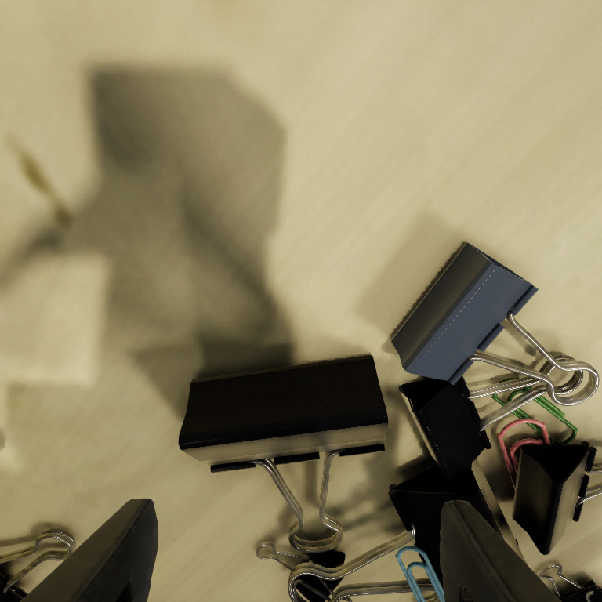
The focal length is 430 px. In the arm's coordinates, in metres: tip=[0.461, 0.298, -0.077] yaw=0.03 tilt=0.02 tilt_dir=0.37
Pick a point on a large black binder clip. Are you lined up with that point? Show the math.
Large black binder clip: pixel (332, 422)
Where the gripper would land: (298, 447)
Error right in the picture ≈ 0.008 m
Error up in the picture ≈ 0.015 m
Picture right, in the arm's axes = (cos(yaw), sin(yaw)) = (cos(0.03), sin(0.03)) = (1.000, 0.030)
Picture up, in the arm's axes = (-sin(yaw), cos(yaw)) = (-0.030, 1.000)
Move = error right · picture right + error up · picture up = 0.008 · (1.000, 0.030) + 0.015 · (-0.030, 1.000) = (0.008, 0.015) m
New position = tip + move = (0.461, 0.298) + (0.008, 0.015) = (0.469, 0.313) m
Length of the move = √(0.008² + 0.015²) = 0.017 m
Lined up (within 0.02 m)? 0.017 < 0.02, so yes
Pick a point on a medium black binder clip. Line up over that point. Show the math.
Medium black binder clip: pixel (460, 431)
Where the gripper would land: (298, 447)
Error right in the picture ≈ 0.045 m
Error up in the picture ≈ 0.001 m
Picture right, in the arm's axes = (cos(yaw), sin(yaw)) = (cos(0.03), sin(0.03)) = (1.000, 0.030)
Picture up, in the arm's axes = (-sin(yaw), cos(yaw)) = (-0.030, 1.000)
Move = error right · picture right + error up · picture up = 0.045 · (1.000, 0.030) + 0.001 · (-0.030, 1.000) = (0.045, 0.002) m
New position = tip + move = (0.461, 0.298) + (0.045, 0.002) = (0.506, 0.300) m
Length of the move = √(0.045² + 0.002²) = 0.045 m
Lined up already (within 0.02 m)? 0.045 ≥ 0.02, so no
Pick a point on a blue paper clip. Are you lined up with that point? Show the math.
Blue paper clip: pixel (436, 587)
Where the gripper would land: (298, 447)
Error right in the picture ≈ 0.043 m
Error up in the picture ≈ -0.049 m
Picture right, in the arm's axes = (cos(yaw), sin(yaw)) = (cos(0.03), sin(0.03)) = (1.000, 0.030)
Picture up, in the arm's axes = (-sin(yaw), cos(yaw)) = (-0.030, 1.000)
Move = error right · picture right + error up · picture up = 0.043 · (1.000, 0.030) + (-0.049) · (-0.030, 1.000) = (0.044, -0.048) m
New position = tip + move = (0.461, 0.298) + (0.044, -0.048) = (0.505, 0.250) m
Length of the move = √(0.044² + (-0.048)²) = 0.065 m
Lined up (within 0.02 m)? 0.065 ≥ 0.02, so no
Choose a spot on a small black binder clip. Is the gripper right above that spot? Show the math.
Small black binder clip: pixel (589, 592)
Where the gripper would land: (298, 447)
Error right in the picture ≈ 0.109 m
Error up in the picture ≈ -0.078 m
Picture right, in the arm's axes = (cos(yaw), sin(yaw)) = (cos(0.03), sin(0.03)) = (1.000, 0.030)
Picture up, in the arm's axes = (-sin(yaw), cos(yaw)) = (-0.030, 1.000)
Move = error right · picture right + error up · picture up = 0.109 · (1.000, 0.030) + (-0.078) · (-0.030, 1.000) = (0.111, -0.075) m
New position = tip + move = (0.461, 0.298) + (0.111, -0.075) = (0.572, 0.223) m
Length of the move = √(0.111² + (-0.075)²) = 0.134 m
Lined up (within 0.02 m)? 0.134 ≥ 0.02, so no
